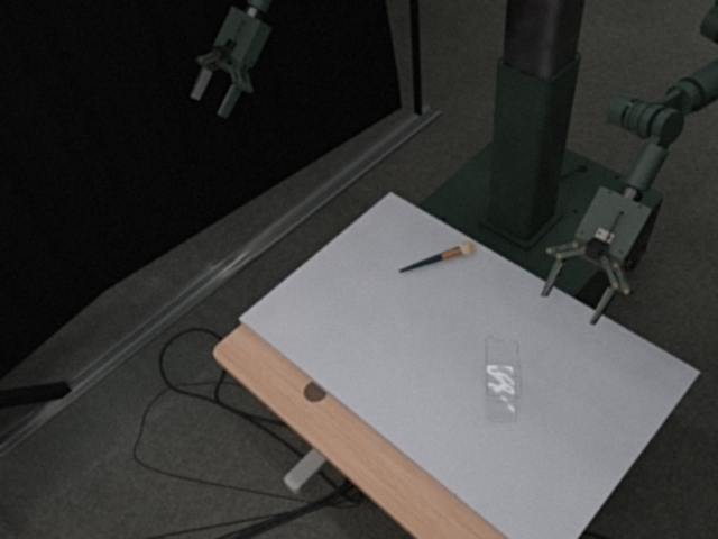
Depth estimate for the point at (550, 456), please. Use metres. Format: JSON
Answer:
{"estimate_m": 1.3}
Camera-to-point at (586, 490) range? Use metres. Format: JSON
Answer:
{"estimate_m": 1.2}
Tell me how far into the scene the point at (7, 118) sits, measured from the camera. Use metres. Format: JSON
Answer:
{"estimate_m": 1.9}
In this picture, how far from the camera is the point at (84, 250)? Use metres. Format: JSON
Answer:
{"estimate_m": 2.3}
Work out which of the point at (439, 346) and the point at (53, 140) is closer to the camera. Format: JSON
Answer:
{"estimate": "point at (439, 346)"}
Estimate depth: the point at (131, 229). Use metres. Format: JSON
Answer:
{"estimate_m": 2.4}
